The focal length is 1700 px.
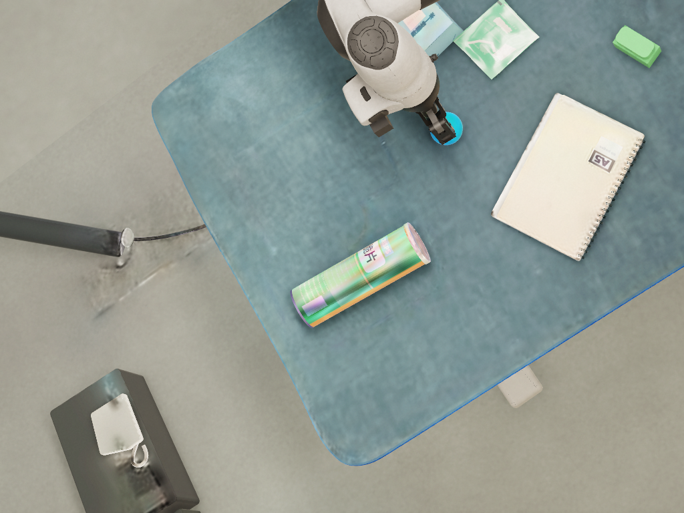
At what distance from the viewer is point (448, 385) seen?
2.56 m

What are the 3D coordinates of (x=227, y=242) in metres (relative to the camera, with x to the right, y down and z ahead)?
(-0.182, -0.022, 2.712)

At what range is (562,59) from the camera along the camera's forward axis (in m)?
2.60

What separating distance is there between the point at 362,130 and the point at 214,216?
0.28 m

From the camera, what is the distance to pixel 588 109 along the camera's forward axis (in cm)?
256.0

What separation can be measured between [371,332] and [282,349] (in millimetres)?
145

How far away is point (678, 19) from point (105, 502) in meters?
1.52

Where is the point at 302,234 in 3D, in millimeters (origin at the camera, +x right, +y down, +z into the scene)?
(-62, -34, 2676)

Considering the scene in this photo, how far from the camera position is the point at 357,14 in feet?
7.39

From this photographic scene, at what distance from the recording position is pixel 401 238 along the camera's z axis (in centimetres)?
255.3

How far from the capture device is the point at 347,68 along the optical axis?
2.71 metres

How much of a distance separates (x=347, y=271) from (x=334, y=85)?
1.067 ft

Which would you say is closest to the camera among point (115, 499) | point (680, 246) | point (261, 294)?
point (680, 246)

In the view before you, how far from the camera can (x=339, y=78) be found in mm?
2705

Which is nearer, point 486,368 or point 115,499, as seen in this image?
point 486,368

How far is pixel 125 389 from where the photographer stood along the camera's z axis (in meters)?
3.40

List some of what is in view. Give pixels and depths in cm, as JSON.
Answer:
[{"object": "green flat packet", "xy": [479, 42], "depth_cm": 263.5}, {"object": "green chips can", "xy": [312, 306], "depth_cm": 258.1}, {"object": "white flat square", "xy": [111, 437], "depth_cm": 337.6}, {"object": "green toy brick", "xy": [634, 41], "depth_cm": 253.2}, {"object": "cream spiral notebook", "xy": [542, 189], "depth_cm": 255.9}]

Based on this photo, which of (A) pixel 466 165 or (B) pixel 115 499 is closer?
(A) pixel 466 165
